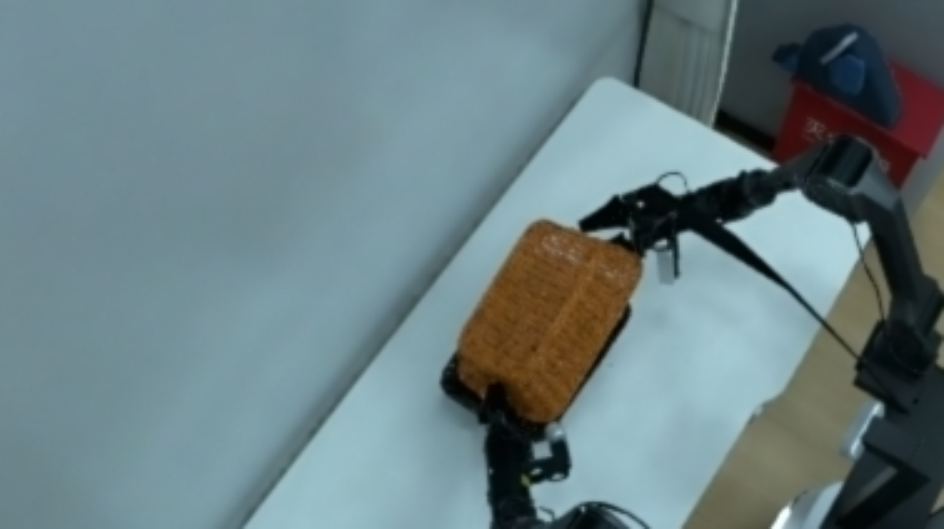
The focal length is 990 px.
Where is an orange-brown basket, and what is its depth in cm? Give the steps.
Pixel: (498, 368)
Opposite edges: (490, 284), (599, 350)
Size in the image = √((599 − 490)² + (350 − 284)²) = 127 px
Real size ≈ 18.6 cm
Distance = focal length × real size / size in the image = 990 × 18.6 / 127 = 145.0 cm
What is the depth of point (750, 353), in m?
1.608
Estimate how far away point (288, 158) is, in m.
1.124
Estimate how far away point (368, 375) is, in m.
1.649
